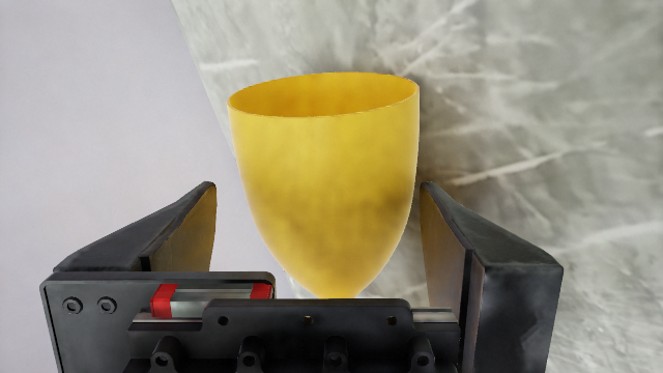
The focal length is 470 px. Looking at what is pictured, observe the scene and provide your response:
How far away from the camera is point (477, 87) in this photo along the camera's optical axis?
0.20 meters

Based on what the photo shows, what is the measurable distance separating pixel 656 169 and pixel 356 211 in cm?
10.7

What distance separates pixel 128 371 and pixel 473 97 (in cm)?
16.3

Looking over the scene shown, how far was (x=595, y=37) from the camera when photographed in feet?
0.54

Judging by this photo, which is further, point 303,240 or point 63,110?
point 63,110

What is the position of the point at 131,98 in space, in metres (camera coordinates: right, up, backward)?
(-0.128, 0.056, -0.302)

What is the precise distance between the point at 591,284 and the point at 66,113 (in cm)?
28.5

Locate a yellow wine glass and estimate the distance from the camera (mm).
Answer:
[299,174], 177 mm

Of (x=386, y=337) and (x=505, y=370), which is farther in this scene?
(x=505, y=370)

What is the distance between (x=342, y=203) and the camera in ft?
0.60

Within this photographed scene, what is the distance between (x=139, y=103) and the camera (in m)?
0.30

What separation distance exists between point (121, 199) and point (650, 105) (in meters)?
0.27

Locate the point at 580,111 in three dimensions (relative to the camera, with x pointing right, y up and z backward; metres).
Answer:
(0.092, 0.028, -0.176)

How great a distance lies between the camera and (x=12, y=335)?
241 millimetres

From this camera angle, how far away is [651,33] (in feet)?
0.51

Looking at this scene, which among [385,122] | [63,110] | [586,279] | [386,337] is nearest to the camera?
[386,337]

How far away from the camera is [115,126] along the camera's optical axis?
0.29 m

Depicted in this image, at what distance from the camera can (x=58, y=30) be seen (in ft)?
0.92
